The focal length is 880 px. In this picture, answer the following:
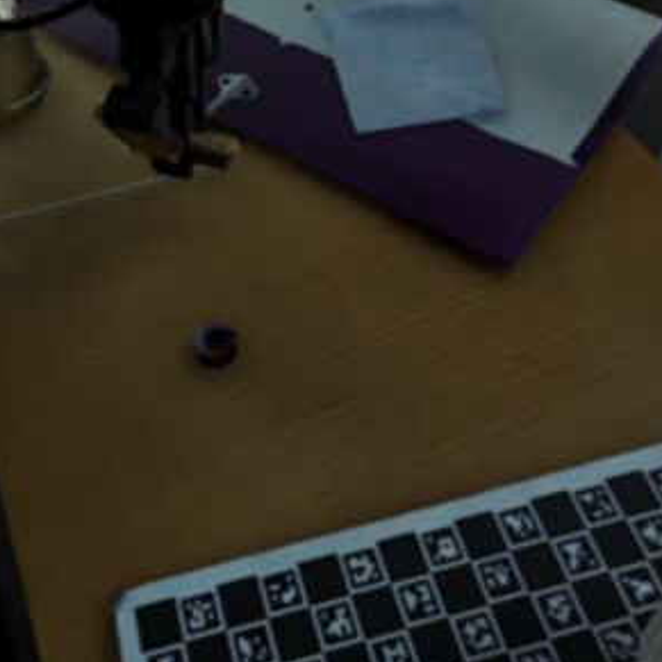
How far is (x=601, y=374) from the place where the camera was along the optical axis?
0.519 metres

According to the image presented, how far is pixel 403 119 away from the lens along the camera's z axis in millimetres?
604

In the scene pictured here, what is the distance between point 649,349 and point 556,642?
0.178m

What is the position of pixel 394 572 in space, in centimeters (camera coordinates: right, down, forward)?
(2.8, 11.1, 44.3)

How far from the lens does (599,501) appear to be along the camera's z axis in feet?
1.535

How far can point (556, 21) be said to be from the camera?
66.2 cm

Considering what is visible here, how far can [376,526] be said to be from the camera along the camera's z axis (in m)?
0.454

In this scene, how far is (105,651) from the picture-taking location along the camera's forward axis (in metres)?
0.425

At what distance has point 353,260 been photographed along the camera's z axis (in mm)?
550

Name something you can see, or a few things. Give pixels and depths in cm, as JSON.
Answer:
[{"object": "purple folder", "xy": [485, 183], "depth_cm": 57.5}, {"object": "paper slip", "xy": [437, 48], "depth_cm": 64.7}]

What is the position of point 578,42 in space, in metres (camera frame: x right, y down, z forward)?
(0.181, -0.213, 0.649)

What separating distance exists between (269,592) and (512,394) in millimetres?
172

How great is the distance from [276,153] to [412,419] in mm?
210

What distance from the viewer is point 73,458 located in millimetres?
472
